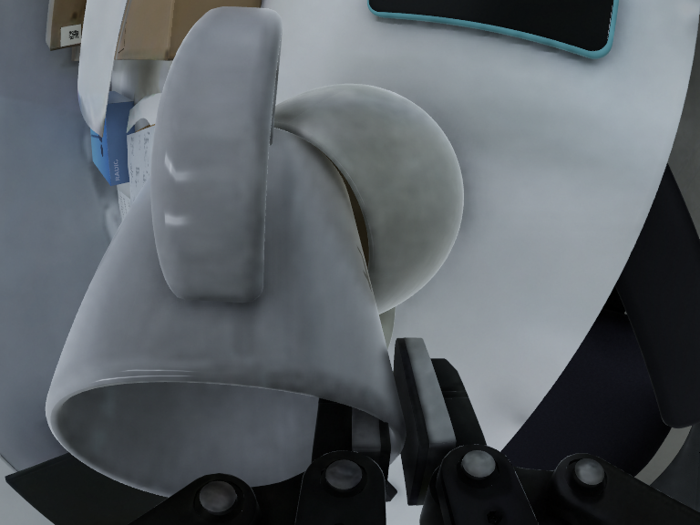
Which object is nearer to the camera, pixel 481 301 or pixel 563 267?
pixel 563 267

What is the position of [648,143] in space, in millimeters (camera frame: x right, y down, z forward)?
(140, -56, 118)

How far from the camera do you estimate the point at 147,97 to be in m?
0.334

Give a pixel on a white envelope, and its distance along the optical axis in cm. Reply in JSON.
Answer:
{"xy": [92, 90], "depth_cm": 30.5}

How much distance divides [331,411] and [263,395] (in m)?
0.063

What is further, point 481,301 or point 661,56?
point 481,301

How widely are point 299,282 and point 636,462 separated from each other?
1.982 feet

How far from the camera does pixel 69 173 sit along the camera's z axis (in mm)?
498

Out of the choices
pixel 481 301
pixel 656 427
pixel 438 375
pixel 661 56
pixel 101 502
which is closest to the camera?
pixel 438 375

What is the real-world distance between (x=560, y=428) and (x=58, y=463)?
96.4 centimetres

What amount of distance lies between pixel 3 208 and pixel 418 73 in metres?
0.690

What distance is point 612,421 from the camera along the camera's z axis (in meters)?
0.370

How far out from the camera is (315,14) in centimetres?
20.5

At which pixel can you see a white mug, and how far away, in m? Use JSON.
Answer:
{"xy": [259, 216], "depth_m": 0.042}

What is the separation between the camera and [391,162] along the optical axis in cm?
12.0

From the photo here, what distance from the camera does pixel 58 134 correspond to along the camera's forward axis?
0.448 m

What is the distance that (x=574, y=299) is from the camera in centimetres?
16.7

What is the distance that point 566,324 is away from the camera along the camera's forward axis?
0.570 feet

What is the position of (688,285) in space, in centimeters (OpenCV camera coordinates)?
(21.7, 1.5, 15.3)
